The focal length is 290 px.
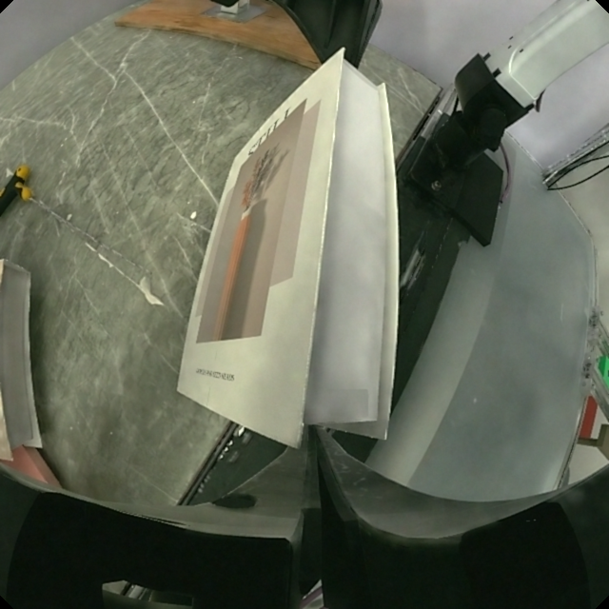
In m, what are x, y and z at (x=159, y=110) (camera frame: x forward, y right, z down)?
(0.270, -0.178, -0.238)

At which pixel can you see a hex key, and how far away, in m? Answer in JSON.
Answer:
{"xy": [11, 192], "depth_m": 0.195}

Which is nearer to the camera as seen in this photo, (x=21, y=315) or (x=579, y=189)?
(x=21, y=315)

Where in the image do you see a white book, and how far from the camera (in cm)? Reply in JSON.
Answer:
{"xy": [320, 314], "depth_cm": 9.6}

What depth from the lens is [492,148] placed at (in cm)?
26.3

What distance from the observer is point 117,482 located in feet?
0.617

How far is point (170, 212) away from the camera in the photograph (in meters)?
0.250

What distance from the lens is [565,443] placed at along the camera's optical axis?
1.066 ft

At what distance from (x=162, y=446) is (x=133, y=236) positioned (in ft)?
0.632

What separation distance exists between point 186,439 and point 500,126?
434 mm

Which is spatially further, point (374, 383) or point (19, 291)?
point (19, 291)

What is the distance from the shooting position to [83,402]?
196 mm

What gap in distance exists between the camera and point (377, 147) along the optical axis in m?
0.141

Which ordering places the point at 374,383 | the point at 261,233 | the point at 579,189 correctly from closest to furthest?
the point at 374,383, the point at 261,233, the point at 579,189

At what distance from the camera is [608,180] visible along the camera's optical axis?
1.343ft

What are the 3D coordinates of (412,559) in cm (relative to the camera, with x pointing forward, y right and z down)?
(1.5, 0.8, 1.9)

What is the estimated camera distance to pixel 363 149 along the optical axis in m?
0.131

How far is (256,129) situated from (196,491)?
37.7 centimetres

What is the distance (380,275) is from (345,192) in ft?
0.125
